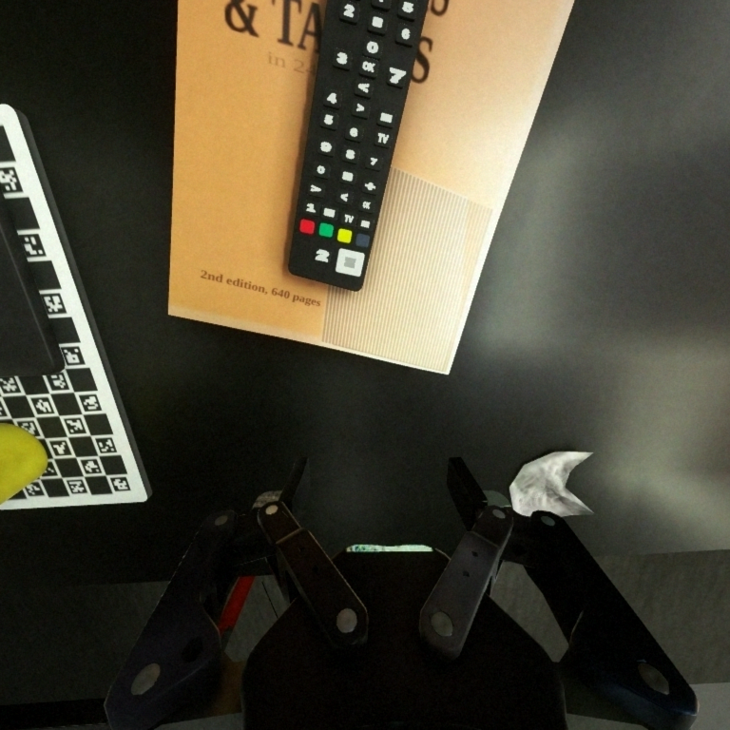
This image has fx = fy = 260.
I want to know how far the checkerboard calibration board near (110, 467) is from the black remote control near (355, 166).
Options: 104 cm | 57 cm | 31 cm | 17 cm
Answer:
31 cm
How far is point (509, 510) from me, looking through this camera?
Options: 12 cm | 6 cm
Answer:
12 cm
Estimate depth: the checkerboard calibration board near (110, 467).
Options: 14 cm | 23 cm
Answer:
23 cm
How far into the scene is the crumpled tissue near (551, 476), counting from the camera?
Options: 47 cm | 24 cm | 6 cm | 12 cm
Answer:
24 cm
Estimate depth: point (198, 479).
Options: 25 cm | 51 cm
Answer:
25 cm
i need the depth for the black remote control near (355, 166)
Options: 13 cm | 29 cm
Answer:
13 cm
